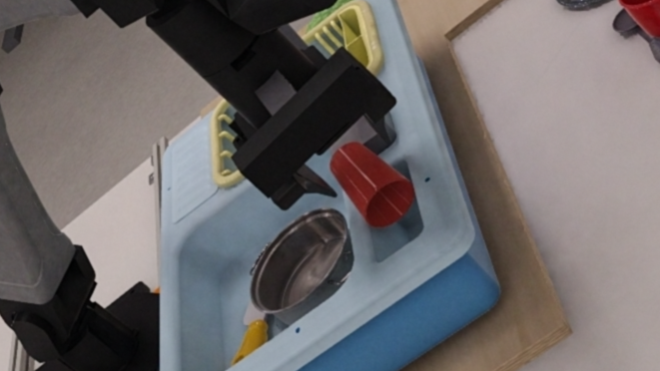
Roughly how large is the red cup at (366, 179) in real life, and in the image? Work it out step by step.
Actual span ~ 6.7 cm
Opposite edges: (337, 150), (402, 216)
Span in pixels = sqrt((402 - 337)**2 + (216 - 150)**2) = 93 px
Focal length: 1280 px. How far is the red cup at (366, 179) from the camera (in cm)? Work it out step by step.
Distance from the camera = focal length * actual span / span in pixels = 1280 * 6.7 / 93 = 92.2 cm
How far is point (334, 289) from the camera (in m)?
0.968
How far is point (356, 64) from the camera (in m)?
0.842
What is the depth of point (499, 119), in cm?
106.6
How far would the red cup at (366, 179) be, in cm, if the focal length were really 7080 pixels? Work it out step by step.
Distance from the camera = focal length * actual span / span in pixels = 7080 * 6.7 / 93 = 510.1 cm
